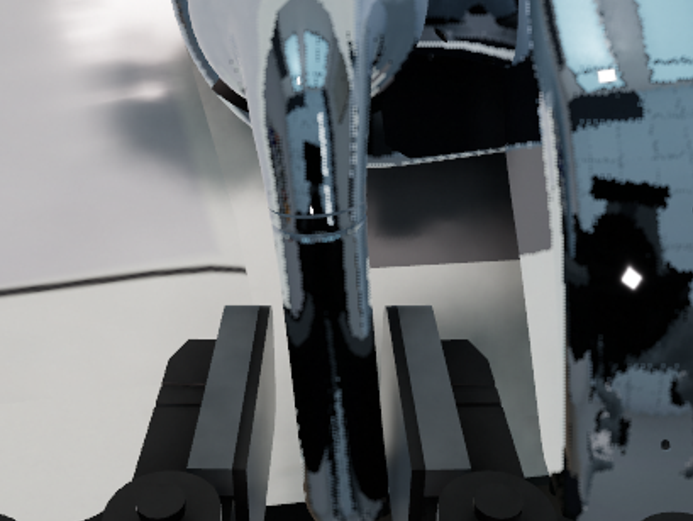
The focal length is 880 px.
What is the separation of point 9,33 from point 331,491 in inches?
3.91

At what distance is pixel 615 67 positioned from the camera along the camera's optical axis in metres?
0.114

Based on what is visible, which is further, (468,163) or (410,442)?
(468,163)

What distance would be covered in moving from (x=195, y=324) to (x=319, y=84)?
0.101m

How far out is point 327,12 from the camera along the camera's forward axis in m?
0.099

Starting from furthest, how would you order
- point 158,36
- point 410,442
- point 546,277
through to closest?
point 158,36 > point 546,277 > point 410,442

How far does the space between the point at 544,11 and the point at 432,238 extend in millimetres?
67

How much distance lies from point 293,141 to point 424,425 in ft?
0.119

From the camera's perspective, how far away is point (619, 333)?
120 millimetres

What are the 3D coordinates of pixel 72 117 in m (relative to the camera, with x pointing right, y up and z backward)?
(-0.051, 0.026, -0.164)

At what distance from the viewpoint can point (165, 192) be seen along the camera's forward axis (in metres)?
0.172

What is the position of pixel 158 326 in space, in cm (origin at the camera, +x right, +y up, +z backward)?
(-4.0, -1.4, -18.7)

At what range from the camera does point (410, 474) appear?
0.319ft

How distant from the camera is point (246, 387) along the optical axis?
10.9 centimetres

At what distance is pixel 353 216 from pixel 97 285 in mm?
97

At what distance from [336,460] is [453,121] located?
6.5 centimetres

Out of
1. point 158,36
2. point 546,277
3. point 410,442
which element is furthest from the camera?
point 158,36

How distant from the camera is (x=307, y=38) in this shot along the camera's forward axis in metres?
0.097

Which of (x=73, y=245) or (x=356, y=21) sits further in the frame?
(x=73, y=245)

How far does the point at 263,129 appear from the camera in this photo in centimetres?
9.9

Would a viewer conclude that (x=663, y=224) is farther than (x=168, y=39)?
No

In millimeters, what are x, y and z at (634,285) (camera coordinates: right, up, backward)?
(38, -3, -117)

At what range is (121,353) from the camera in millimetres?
190
